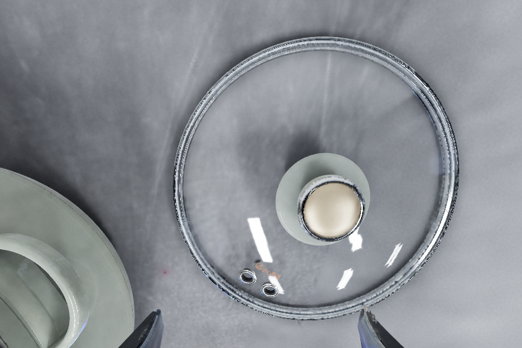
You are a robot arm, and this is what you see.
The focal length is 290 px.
How far must I push the gripper forward so the fingertips line up with the lid (cm)?
7.8
How far past the fingertips, in the pointing direction, is the spot at pixel (85,79) (cm)?
16.3
How far sideways must you move the gripper to be aligned with the lid (cm)?
right 3.7
how far is the spot at pixel (356,0) away from the gripper tips
Give it in cm.
23.5
